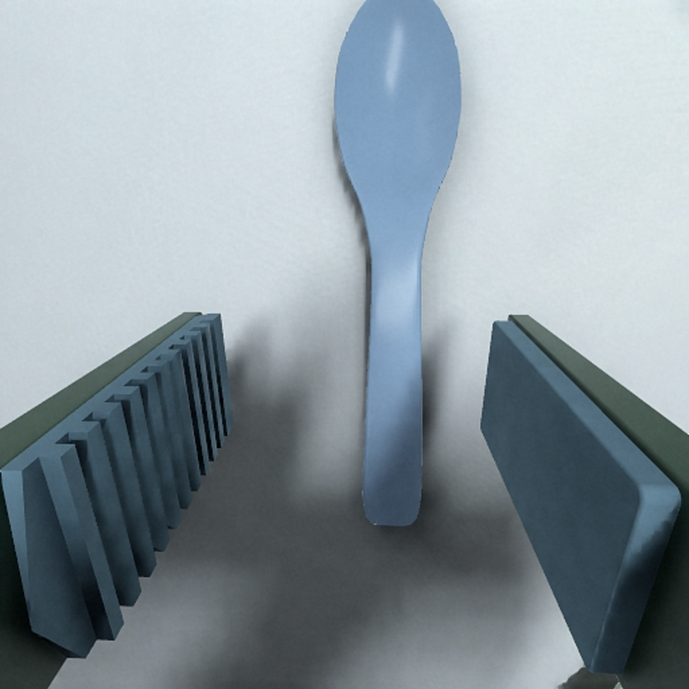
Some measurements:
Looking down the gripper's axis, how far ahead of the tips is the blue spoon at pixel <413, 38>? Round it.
Around 7 centimeters to go.
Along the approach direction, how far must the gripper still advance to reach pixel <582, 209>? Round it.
Approx. 6 centimeters.
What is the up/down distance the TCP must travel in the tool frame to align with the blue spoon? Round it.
Looks like 7 centimeters up.
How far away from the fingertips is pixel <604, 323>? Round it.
Roughly 9 centimeters.
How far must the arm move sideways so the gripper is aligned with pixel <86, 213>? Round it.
Approximately 9 centimeters left.
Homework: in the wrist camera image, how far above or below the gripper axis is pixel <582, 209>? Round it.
Moving 3 centimeters up aligns it.
